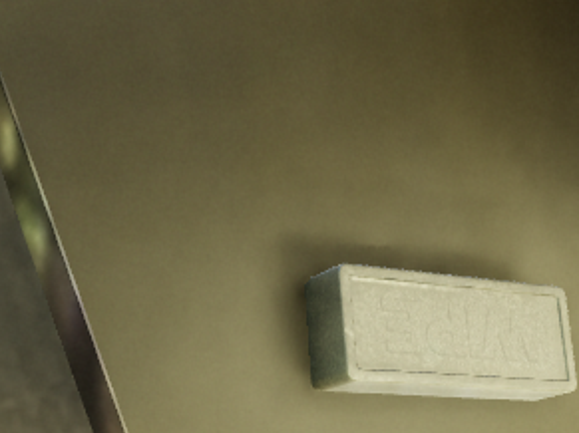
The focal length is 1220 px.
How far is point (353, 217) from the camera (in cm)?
55.2
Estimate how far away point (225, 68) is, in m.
0.534
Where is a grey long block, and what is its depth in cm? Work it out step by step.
Location: (516, 352)
Opposite edges: (437, 397), (443, 274)
Size in pixels = sqrt((443 - 437)^2 + (397 - 274)^2) = 123 px
Real size: about 5.4 cm
Depth = focal length * real size / size in pixels = 1220 * 5.4 / 123 = 53.6 cm
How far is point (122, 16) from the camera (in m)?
0.512
